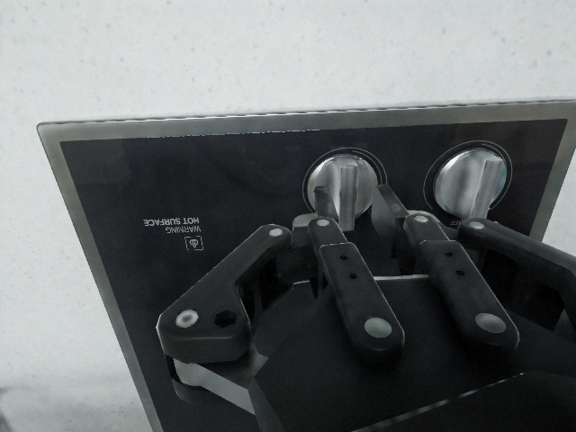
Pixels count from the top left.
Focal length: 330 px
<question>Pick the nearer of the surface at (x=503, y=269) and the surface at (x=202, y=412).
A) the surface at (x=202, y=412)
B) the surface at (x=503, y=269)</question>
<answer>B) the surface at (x=503, y=269)</answer>
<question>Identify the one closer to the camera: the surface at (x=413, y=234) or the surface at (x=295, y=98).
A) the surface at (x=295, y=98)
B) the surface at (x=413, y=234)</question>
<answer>B) the surface at (x=413, y=234)</answer>
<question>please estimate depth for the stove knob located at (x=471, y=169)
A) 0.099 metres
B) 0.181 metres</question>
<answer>B) 0.181 metres</answer>
